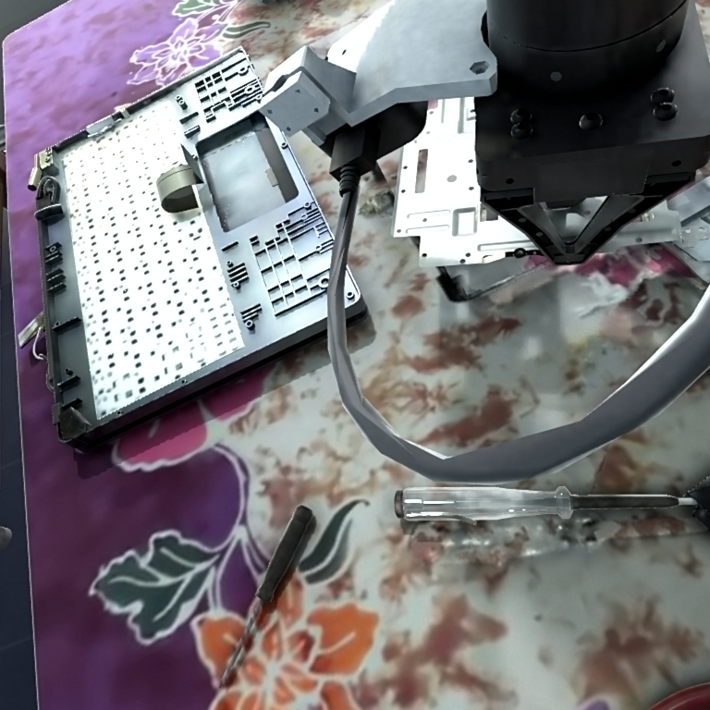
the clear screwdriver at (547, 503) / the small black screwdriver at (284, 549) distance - 5 inches
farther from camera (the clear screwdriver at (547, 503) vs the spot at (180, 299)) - the spot at (180, 299)
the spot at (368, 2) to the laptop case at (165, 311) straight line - 14 inches
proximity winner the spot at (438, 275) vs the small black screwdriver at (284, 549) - the small black screwdriver at (284, 549)
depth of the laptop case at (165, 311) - 15 inches
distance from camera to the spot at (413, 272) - 14 inches
